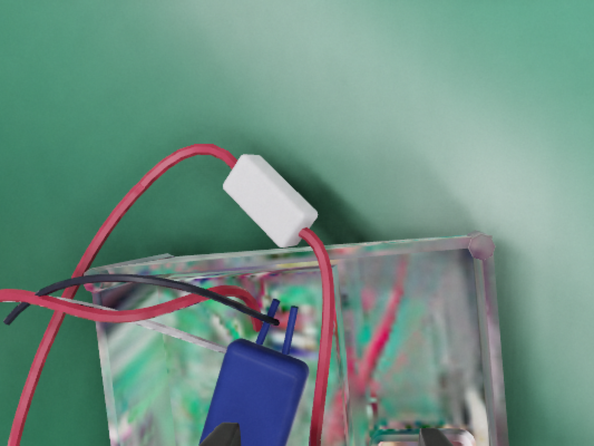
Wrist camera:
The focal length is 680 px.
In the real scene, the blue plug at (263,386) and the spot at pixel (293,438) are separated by 0.6in, point to point.
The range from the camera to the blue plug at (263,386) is 5.4in.
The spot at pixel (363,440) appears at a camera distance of 6.0in.
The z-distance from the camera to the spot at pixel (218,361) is 5.8in.
